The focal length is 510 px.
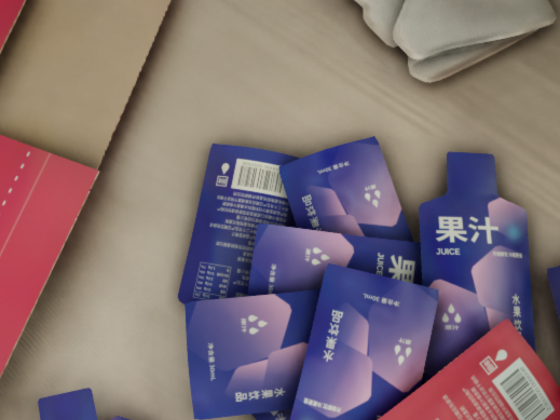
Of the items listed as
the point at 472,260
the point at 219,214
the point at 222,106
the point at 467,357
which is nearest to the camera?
the point at 467,357

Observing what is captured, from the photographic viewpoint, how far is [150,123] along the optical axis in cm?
35.6

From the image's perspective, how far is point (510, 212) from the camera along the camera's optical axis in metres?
0.299

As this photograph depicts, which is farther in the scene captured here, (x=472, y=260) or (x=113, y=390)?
(x=113, y=390)

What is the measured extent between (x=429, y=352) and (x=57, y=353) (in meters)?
0.229

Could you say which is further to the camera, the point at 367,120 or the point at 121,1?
the point at 121,1

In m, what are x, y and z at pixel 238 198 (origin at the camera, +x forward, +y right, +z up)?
(0.320, -0.025, 0.007)

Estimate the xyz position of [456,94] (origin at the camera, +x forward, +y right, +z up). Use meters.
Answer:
(0.328, 0.115, 0.075)

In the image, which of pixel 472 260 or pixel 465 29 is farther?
pixel 465 29

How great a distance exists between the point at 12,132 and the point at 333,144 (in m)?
0.214

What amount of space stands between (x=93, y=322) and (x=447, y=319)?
21.8cm

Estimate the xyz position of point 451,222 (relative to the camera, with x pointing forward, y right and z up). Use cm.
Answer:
(29.4, 9.9, -0.7)

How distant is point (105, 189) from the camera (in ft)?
1.151

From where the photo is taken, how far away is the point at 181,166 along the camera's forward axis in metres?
0.346

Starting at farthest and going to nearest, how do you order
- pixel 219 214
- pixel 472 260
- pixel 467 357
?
pixel 219 214 > pixel 472 260 > pixel 467 357

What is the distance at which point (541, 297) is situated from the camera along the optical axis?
29.6 cm

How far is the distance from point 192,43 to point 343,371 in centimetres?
24.2

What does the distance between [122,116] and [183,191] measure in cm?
7.2

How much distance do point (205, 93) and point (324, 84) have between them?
81mm

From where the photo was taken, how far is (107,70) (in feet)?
1.165

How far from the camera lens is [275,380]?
27.9 centimetres

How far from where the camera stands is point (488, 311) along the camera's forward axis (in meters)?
0.280

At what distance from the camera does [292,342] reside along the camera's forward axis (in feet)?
0.916
